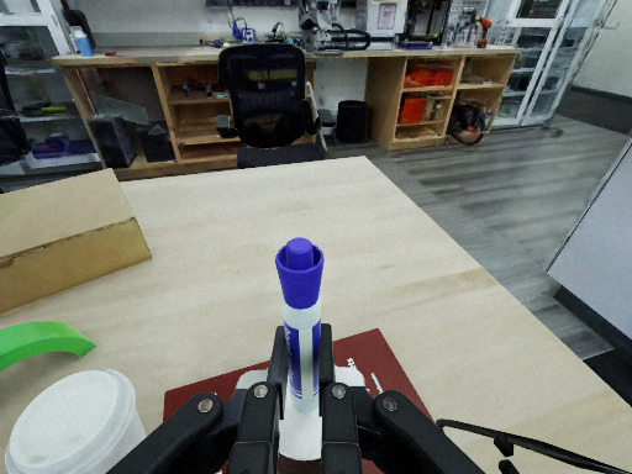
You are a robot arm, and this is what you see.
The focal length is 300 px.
(1) In this wrist-cam shot, is the green arch near column 22, row 340 on the left or the right side of the fingers?
Solution: left
(2) how far is the brown cardboard box near column 63, row 256 off the gripper centerline, left or right in metres? Leave out the unit. Count right as positive.
Solution: -0.35
(3) Up or down in the image to point at the green arch near column 22, row 340?
Solution: down
(4) How far to go forward till I'm level with the brown cardboard box near column 63, row 256 in metres? Leave out the unit.
Solution: 0.26
(5) How far ahead along the tool axis is the green arch near column 22, row 340 from the TCP in metres? Leave out the unit.
Solution: 0.13
